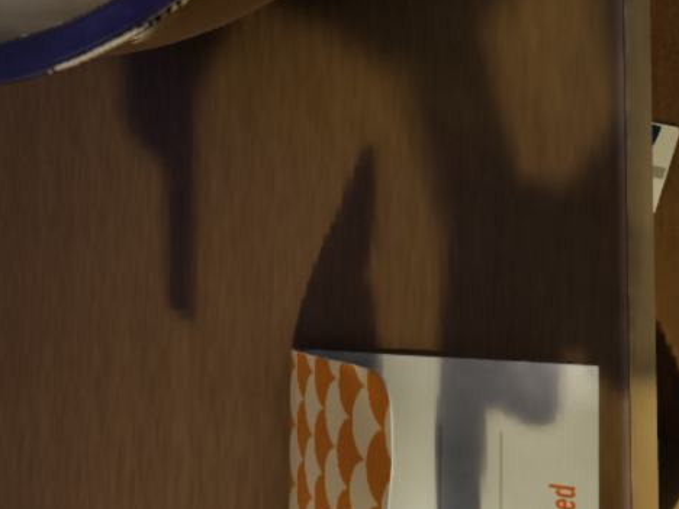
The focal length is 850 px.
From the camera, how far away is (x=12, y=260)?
243 millimetres

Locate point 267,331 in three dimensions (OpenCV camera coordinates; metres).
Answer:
(-0.017, 0.018, 0.201)

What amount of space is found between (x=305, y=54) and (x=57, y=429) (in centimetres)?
12.4

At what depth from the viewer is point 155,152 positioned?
0.718 feet

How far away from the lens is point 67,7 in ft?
0.655

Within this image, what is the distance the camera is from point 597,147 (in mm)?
168

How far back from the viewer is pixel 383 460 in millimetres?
149

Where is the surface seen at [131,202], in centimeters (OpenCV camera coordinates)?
(-5.5, -1.4, 22.2)

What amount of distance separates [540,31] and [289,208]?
0.220ft

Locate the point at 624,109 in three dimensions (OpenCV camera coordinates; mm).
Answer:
(54, -28, 166)

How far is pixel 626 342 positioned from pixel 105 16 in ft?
0.361

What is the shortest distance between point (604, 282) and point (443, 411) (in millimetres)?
42

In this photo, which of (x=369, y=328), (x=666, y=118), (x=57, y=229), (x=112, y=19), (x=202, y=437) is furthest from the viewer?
(x=666, y=118)

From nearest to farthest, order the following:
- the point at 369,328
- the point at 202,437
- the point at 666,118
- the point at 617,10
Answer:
1. the point at 617,10
2. the point at 369,328
3. the point at 202,437
4. the point at 666,118

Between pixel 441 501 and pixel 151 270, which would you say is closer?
pixel 441 501

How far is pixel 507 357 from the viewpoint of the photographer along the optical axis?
17.4 centimetres

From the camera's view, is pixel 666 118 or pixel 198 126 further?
pixel 666 118

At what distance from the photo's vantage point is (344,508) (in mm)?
162

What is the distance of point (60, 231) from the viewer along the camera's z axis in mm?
234

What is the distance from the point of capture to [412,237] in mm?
185

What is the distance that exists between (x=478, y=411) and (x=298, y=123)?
0.077m
